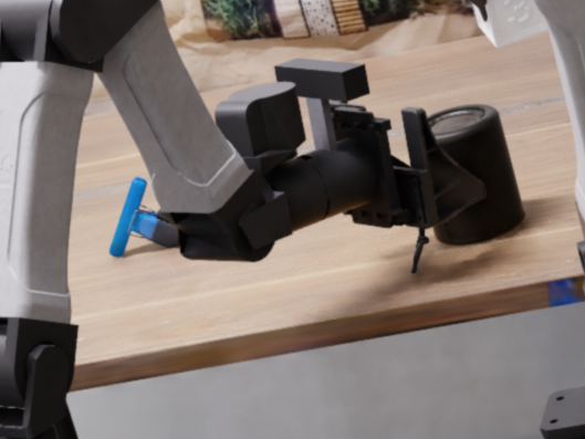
**What distance separates the blue bag clip @ [139, 221] from the camera in m? Use a full sentence.**
The blue bag clip @ [139, 221] appears at a camera distance of 3.01 m.

**Say whether point [207, 364] is located less than 5 m from the camera that shot this.**
Yes

**point [547, 314] vs point [375, 267], which is further away
Use a full sentence.**
For point [547, 314] versus point [375, 267], the deeper object is point [547, 314].

**Depth to point [498, 165], please. Measure in m. Use a full sentence.**
The range from the camera to point [498, 165] is 2.79 m.

**Can you tell how far point [264, 225] is from the camera in m? Use a full sentence.**
From the lens, point [264, 225] is about 2.63 m away.

**How far is point [453, 376] from where the picture was taken in m? Use a full sentence.**
Along the camera's viewing axis, point [453, 376] is 4.36 m out.

**From where this photo was taken, how far away is point [134, 274] in m? Use a full sentence.**
Measured from the camera, point [134, 274] is 2.97 m away.

